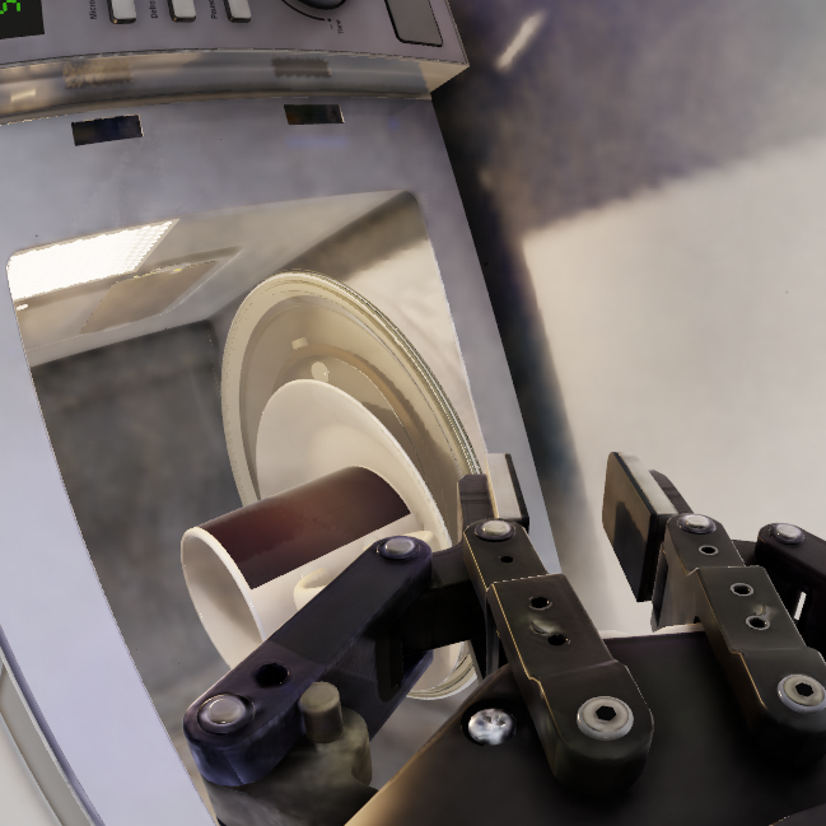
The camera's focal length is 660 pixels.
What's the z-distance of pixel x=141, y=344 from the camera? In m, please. 0.444
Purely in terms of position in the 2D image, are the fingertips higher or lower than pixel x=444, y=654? higher
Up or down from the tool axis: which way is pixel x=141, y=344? down
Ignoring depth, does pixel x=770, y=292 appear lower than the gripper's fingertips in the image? no
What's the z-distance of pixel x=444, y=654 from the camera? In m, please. 0.338
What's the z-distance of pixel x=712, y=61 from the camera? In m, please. 0.206
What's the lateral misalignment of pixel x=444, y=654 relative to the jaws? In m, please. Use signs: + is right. -0.027
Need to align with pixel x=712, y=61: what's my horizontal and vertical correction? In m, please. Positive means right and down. (+0.072, -0.130)
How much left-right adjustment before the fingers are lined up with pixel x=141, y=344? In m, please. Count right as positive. -0.243
